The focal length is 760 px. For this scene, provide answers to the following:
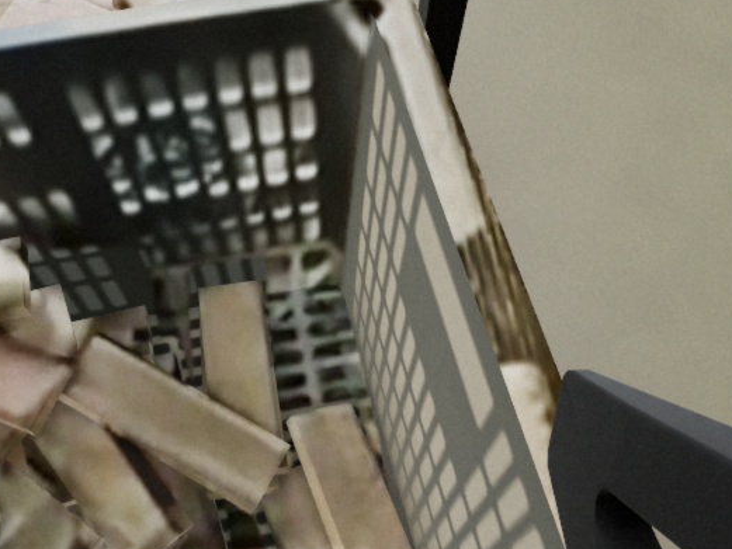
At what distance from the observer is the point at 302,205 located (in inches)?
19.90

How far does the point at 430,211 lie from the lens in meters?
0.345

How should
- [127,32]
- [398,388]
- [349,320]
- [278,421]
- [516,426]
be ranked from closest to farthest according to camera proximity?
[516,426], [127,32], [398,388], [278,421], [349,320]

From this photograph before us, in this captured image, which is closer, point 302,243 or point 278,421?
point 278,421

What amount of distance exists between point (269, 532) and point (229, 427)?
89mm

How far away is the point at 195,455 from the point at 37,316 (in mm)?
151

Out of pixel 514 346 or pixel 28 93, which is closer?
pixel 514 346

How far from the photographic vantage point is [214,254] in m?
0.529

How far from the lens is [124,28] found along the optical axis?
14.40 inches

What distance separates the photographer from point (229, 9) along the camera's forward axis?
0.375m

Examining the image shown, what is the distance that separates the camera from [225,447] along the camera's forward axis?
466 mm

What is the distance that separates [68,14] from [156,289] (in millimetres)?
222

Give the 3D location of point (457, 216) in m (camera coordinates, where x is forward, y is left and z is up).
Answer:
(0.326, -0.038, 0.024)

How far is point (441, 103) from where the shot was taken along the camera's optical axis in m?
0.355

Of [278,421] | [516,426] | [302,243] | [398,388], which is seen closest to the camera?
[516,426]

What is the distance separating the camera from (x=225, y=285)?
0.562 meters

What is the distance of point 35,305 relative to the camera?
500 millimetres

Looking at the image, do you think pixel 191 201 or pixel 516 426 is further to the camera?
pixel 191 201

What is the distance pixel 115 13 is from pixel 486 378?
0.250 metres

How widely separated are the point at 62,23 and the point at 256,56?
0.315 ft

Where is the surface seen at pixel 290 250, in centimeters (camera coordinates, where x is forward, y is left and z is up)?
(54.6, 5.5, 1.7)

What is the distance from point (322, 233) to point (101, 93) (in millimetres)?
196

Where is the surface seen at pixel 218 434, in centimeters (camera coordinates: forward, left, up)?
(46.9, 9.3, -10.2)
